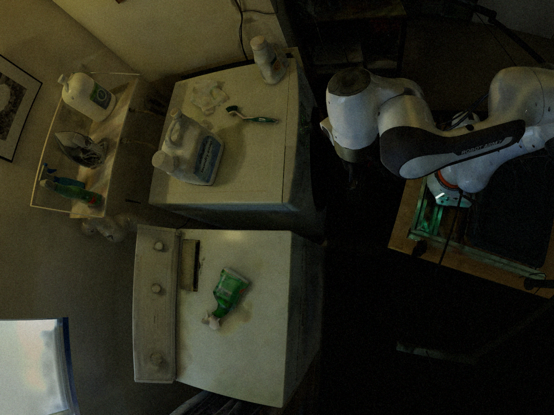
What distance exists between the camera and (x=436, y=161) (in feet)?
1.117

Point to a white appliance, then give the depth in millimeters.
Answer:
[307,331], 1260 millimeters

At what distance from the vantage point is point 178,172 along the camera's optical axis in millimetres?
919

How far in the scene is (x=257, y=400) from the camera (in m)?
0.902

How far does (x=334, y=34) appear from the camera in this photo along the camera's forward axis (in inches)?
52.05

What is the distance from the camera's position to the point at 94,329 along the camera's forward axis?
0.996 metres

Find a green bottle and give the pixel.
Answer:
(93, 199)

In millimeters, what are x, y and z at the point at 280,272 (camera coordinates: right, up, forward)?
(12, -245, 996)

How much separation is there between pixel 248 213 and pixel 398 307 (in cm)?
121.9

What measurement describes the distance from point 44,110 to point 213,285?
1063 mm

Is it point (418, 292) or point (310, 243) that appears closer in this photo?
point (310, 243)

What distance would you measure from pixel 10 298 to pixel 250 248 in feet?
3.340

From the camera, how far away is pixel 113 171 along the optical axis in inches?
47.43

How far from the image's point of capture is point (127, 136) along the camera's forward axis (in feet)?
4.243

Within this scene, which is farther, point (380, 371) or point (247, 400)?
point (380, 371)

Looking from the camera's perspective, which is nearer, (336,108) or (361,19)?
(336,108)

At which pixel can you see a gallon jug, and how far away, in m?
(80, 89), 0.810 m

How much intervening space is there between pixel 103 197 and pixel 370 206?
161.6 centimetres

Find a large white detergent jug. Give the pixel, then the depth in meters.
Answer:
[200,167], 0.955 meters

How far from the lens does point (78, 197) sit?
2.613ft

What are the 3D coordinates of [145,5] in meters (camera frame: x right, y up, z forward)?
(-0.582, 0.893, 0.856)

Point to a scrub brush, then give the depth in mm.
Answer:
(233, 110), 1085 mm
